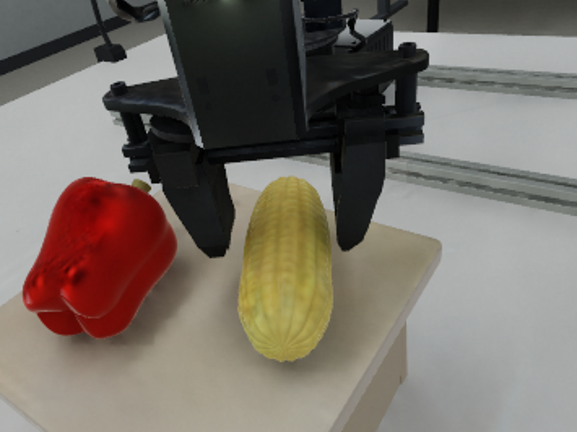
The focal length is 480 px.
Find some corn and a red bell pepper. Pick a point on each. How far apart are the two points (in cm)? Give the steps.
Corn: pixel (290, 257), depth ~ 16.3 cm
Red bell pepper: pixel (99, 289), depth ~ 17.1 cm
Offset in the image plane ~ 6.8 cm
Depth offset = 17.1 - 16.3 = 0.8 cm
Distance = sqrt(offset in the image plane**2 + depth offset**2) = sqrt(6.8**2 + 0.8**2) = 6.8 cm
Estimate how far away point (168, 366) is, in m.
0.18
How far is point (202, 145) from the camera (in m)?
0.13
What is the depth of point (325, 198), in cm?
43.0
